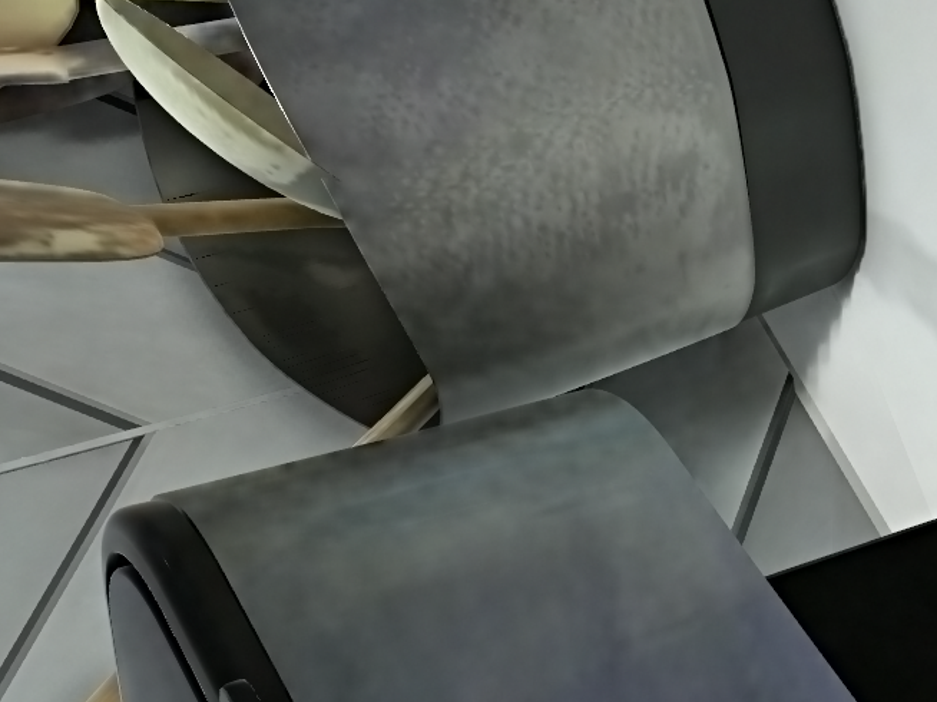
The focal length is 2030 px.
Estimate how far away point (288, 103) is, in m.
0.47
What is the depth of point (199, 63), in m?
0.53
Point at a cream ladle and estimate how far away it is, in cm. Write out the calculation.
Position in the image: (258, 132)
Opposite edges: (100, 21), (320, 179)
Size in the image = sqrt((320 - 100)^2 + (179 - 21)^2) = 271 px
Actual size: about 6.4 cm
Depth = focal length * actual size / size in the image = 2030 * 6.4 / 271 = 47.9 cm
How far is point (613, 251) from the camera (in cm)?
51.8
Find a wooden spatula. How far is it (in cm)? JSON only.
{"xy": [16, 218], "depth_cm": 44.5}
